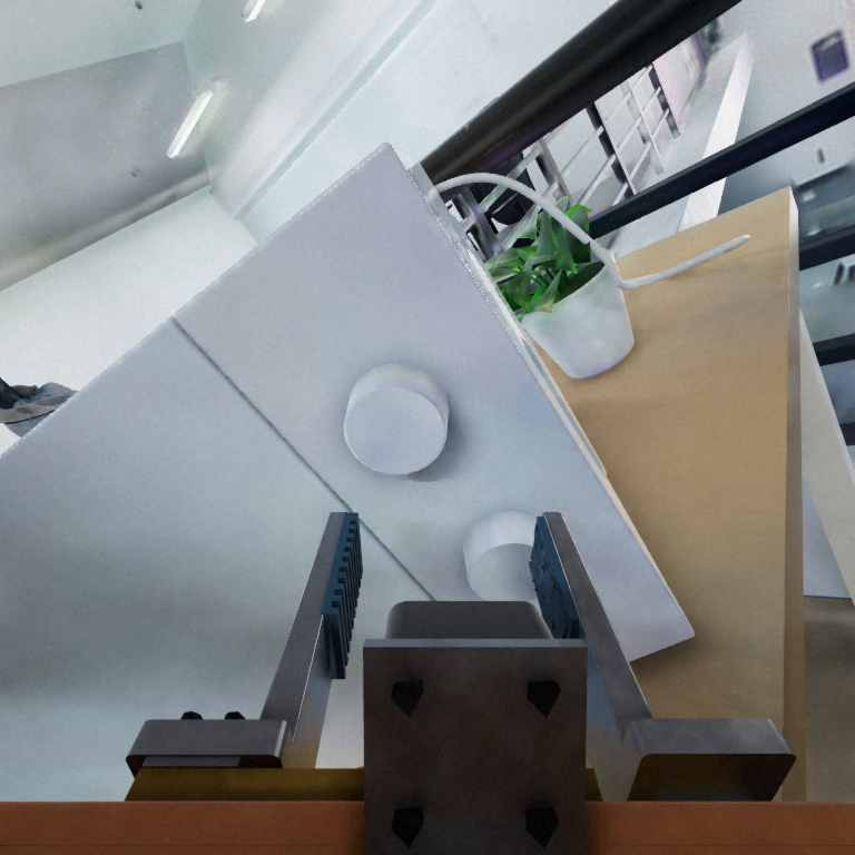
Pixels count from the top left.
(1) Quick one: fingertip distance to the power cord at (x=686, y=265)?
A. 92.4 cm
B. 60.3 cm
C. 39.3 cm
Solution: C
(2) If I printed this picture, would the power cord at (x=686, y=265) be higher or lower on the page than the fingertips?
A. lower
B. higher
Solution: B
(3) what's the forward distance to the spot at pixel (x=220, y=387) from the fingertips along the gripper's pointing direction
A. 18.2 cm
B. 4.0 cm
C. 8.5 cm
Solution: B
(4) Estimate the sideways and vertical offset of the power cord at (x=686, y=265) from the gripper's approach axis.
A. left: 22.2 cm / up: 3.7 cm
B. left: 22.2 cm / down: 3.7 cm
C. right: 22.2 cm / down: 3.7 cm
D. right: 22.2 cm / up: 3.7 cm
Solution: D
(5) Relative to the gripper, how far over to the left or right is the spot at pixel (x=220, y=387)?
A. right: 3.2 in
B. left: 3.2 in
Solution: B
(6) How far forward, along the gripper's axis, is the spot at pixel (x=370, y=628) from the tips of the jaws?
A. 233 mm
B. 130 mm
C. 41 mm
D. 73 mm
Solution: C
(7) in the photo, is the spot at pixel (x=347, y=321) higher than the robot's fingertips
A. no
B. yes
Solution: B
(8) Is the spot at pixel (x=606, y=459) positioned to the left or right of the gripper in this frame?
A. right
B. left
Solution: A
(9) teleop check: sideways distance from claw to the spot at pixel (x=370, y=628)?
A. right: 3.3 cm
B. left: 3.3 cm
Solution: B
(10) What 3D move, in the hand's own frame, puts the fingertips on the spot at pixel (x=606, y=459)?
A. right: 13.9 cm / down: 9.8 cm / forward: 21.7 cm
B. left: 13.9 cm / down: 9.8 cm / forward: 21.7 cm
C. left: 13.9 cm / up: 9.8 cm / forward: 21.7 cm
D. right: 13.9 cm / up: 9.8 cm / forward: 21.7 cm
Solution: A
